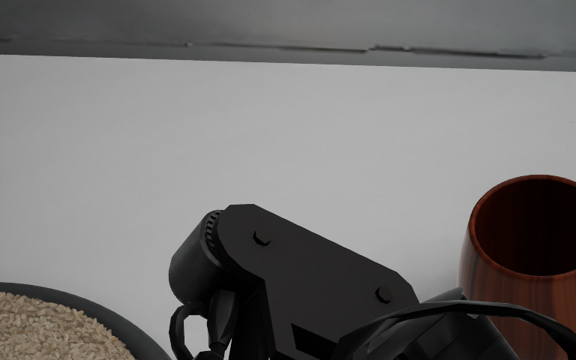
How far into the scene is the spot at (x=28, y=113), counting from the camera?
1.064m.
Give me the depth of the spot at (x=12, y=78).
1.084m.
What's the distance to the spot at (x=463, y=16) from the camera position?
1.066m.
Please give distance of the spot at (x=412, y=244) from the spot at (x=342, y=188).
0.054m.
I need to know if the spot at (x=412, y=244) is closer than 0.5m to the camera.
No.
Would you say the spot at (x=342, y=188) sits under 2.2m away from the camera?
Yes.
